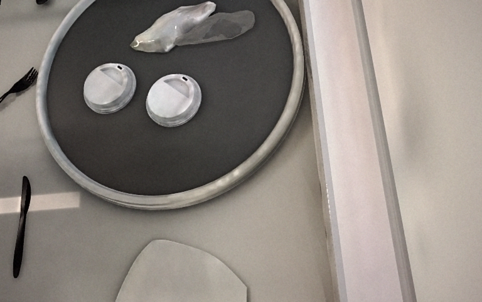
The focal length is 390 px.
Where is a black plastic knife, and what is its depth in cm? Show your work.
Pixel: (24, 199)
Opposite edges: (16, 277), (27, 178)
Size in the image = sqrt((27 - 16)^2 + (277 - 178)^2) = 100 px
Real size: about 15.6 cm
Distance = focal length * real size / size in the image = 390 * 15.6 / 100 = 60.8 cm
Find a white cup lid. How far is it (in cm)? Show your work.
Pixel: (177, 102)
Opposite edges: (146, 100), (200, 100)
Size in the image = 200 - 146 = 54 px
Real size: about 8.5 cm
Distance = focal length * real size / size in the image = 390 * 8.5 / 54 = 61.4 cm
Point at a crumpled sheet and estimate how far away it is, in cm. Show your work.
Pixel: (187, 29)
Opposite edges: (135, 37), (252, 12)
Size in the image = sqrt((252 - 135)^2 + (37 - 12)^2) = 120 px
Real size: about 20.4 cm
Distance = focal length * real size / size in the image = 390 * 20.4 / 120 = 66.3 cm
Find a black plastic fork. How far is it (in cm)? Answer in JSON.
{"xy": [18, 86], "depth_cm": 71.2}
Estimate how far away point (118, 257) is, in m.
0.586
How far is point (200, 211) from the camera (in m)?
0.589
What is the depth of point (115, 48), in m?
0.683
